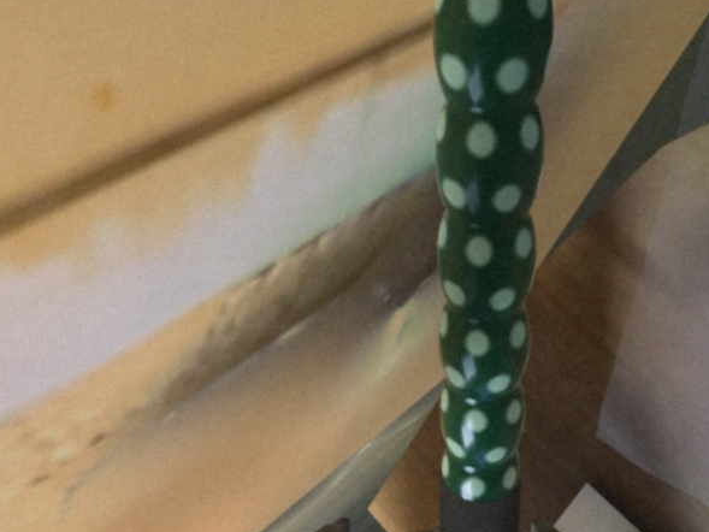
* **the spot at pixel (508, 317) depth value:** 0.139 m.
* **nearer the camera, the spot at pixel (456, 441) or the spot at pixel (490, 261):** The spot at pixel (490, 261).
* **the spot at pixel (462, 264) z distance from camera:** 0.131 m.
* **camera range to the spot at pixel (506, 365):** 0.142 m.
